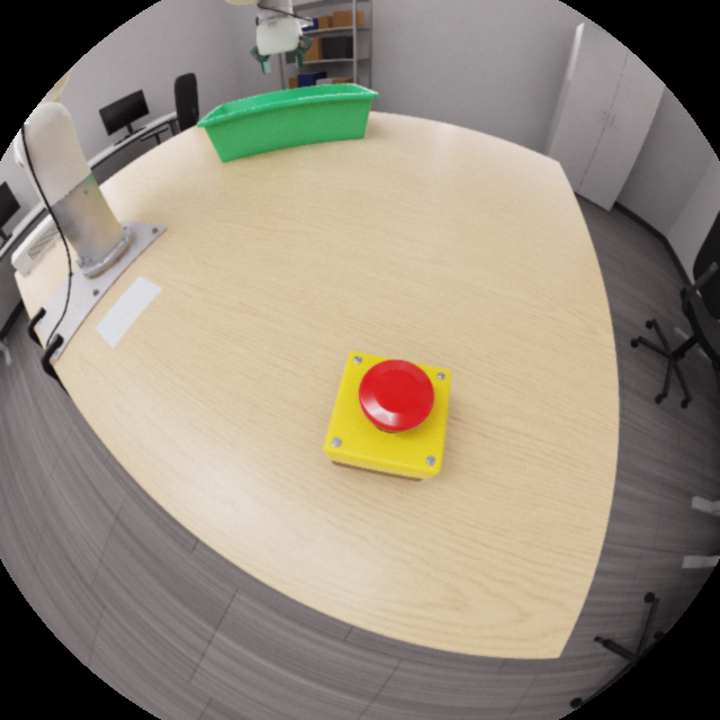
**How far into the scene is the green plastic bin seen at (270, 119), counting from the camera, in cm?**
43.9 centimeters

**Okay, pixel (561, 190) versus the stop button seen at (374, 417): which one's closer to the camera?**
the stop button seen at (374, 417)

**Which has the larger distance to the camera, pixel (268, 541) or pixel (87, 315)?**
pixel (87, 315)

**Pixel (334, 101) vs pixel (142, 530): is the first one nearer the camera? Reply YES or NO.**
YES

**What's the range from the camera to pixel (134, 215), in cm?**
42.4 centimeters

